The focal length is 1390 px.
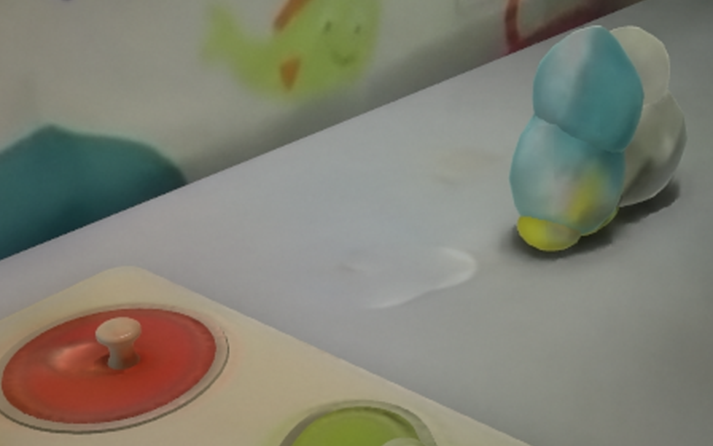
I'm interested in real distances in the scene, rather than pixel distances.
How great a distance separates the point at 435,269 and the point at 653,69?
0.295 ft

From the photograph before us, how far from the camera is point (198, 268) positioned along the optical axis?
0.43 metres

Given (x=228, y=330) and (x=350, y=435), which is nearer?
(x=350, y=435)

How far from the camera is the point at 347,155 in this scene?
1.640 ft

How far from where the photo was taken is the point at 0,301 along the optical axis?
422mm

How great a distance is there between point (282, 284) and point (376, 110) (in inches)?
5.43

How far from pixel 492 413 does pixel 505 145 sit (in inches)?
6.61

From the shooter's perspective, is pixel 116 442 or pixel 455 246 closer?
pixel 116 442

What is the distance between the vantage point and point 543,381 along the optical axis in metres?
0.36

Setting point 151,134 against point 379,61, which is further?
point 379,61

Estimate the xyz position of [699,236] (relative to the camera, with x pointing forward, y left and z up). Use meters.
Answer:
(0.421, -0.104, -0.004)

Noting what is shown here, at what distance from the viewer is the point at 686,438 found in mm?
330

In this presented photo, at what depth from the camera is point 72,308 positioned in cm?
40.0

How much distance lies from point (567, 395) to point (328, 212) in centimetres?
13.3

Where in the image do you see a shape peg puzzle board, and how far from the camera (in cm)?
(215, 442), 33.4 cm

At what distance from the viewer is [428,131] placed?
513 millimetres

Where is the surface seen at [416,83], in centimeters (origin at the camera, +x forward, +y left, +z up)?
(57.9, -2.5, 5.8)

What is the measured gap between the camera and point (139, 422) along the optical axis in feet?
1.12
